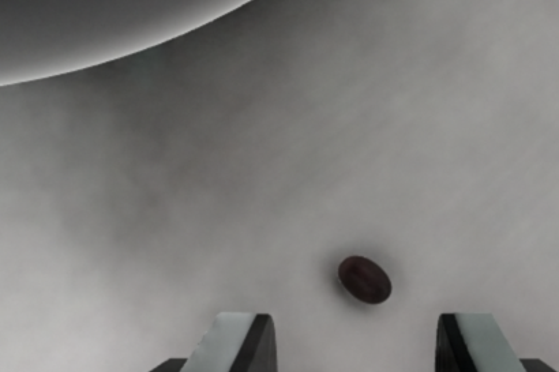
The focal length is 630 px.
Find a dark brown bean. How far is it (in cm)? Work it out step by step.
Position in the image: (359, 269)
Endpoints: (343, 259), (385, 301)
Size in the image = √((385 - 343)² + (301 - 259)²) = 59 px
Real size ≈ 1.1 cm
Distance from the camera = focal length × real size / size in the image = 630 × 1.1 / 59 = 11.7 cm
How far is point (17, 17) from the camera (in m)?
0.06
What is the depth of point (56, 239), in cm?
12.3
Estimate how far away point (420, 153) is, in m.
0.12
